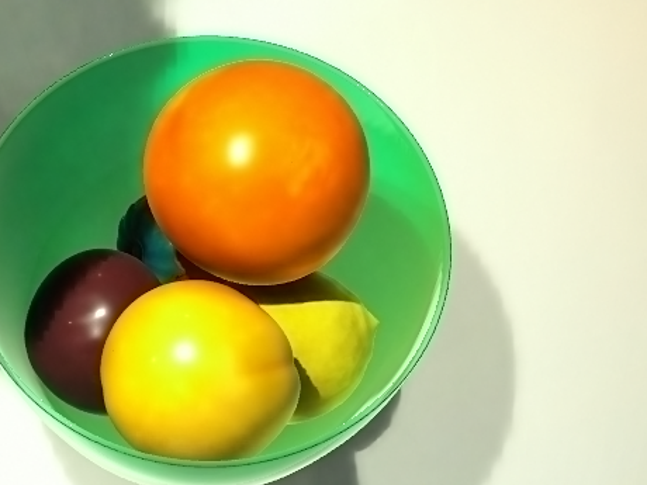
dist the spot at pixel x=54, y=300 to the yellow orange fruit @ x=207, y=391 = 7.8 cm
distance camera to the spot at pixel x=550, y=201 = 111.3 cm
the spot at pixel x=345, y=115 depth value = 101.5 cm
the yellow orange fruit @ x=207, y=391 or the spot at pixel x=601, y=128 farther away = The spot at pixel x=601, y=128
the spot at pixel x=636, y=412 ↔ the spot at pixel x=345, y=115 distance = 15.2 cm
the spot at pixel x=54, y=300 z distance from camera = 102.9 cm
